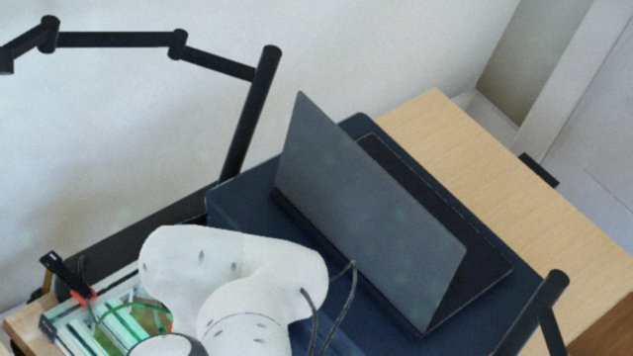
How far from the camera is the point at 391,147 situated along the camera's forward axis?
2137 millimetres

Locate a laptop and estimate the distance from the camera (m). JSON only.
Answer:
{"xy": [330, 191], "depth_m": 1.844}

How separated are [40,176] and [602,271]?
1106 millimetres

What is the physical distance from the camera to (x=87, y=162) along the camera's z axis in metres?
2.367

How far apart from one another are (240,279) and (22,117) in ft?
2.600

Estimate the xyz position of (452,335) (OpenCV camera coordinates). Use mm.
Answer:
(215, 250, 1892)

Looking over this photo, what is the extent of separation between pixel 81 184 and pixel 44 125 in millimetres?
262

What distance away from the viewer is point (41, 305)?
6.328 feet

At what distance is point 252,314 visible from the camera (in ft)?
4.619

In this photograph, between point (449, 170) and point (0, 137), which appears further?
point (449, 170)

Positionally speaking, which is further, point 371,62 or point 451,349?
point 371,62

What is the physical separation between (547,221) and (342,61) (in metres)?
0.692

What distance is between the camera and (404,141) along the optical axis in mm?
2423

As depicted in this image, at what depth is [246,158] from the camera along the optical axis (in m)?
2.842

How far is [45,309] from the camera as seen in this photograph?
1.926 metres

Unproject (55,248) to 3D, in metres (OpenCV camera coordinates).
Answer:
(-0.550, 0.149, 2.525)

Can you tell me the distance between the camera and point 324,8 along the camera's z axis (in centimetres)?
258.0

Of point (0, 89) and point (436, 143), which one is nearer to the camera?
point (0, 89)
